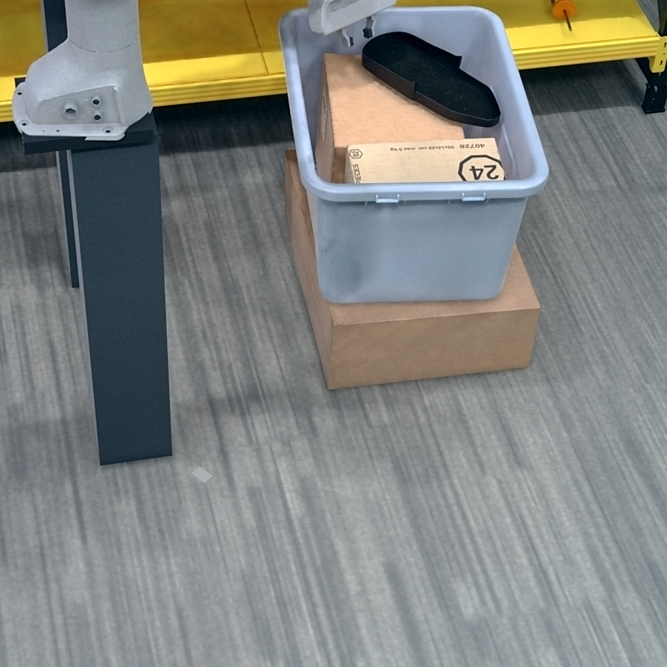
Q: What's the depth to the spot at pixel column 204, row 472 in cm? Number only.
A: 318
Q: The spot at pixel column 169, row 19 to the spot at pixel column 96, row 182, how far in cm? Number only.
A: 125
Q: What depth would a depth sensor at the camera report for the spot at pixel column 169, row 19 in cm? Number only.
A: 384
